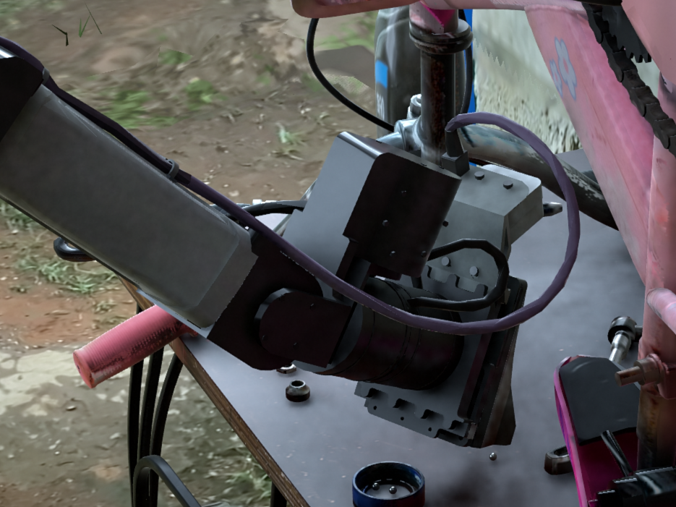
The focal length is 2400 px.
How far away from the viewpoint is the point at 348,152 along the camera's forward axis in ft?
4.149

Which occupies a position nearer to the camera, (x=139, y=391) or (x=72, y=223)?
(x=72, y=223)

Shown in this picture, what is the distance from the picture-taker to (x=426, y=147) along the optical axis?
1.524 m

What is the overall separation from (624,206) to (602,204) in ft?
1.309

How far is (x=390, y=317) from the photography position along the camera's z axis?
122.5 centimetres

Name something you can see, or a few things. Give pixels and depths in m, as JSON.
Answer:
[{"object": "socket wrench", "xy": [619, 342], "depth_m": 1.553}, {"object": "blue round container", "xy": [380, 505], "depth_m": 1.394}]

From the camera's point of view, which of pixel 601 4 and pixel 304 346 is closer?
pixel 601 4

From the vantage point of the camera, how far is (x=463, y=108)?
1.570 metres

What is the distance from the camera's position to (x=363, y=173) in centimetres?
125.3

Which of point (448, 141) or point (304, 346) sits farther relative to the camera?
point (448, 141)

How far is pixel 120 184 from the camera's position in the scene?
45.10 inches

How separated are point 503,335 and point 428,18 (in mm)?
227

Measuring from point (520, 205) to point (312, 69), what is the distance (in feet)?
0.787

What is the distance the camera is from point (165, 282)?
118.1cm

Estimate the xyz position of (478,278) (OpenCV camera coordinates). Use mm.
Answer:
(80, 14, 1354)

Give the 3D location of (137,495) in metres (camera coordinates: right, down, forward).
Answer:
(-0.148, 0.178, 1.763)

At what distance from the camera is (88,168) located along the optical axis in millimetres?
1131

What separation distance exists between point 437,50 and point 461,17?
5.0cm
